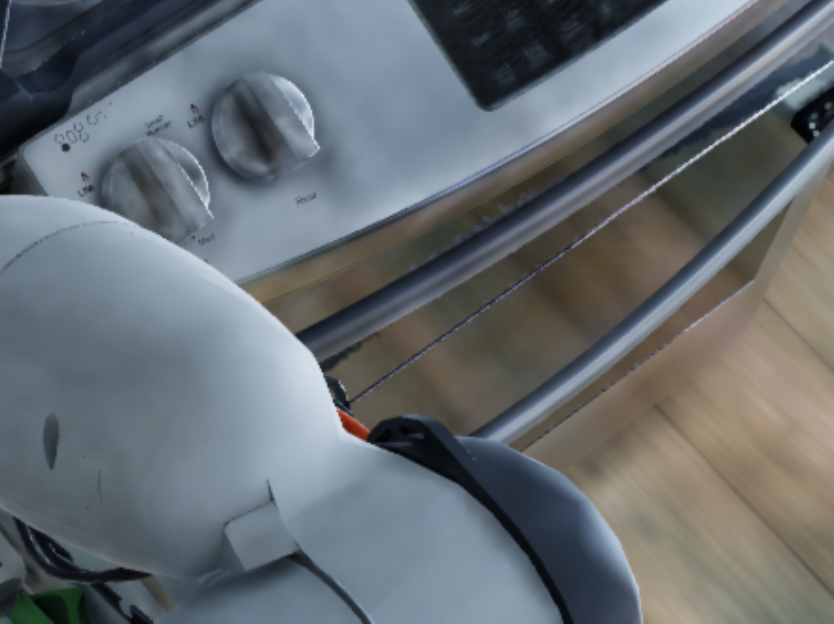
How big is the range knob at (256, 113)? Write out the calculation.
Physical size ≈ 5.4 cm
Opposite edges: (238, 77), (287, 174)
Size in pixels = √((287 - 238)² + (174 - 77)²) = 109 px
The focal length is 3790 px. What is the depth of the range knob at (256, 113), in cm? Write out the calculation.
Distance = focal length × physical size / size in pixels = 3790 × 5.4 / 109 = 187.8 cm
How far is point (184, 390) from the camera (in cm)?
122.5
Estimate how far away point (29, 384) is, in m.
1.257
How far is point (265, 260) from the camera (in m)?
1.889
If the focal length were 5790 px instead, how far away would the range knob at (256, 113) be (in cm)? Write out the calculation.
Distance = focal length × physical size / size in pixels = 5790 × 5.4 / 109 = 286.8 cm
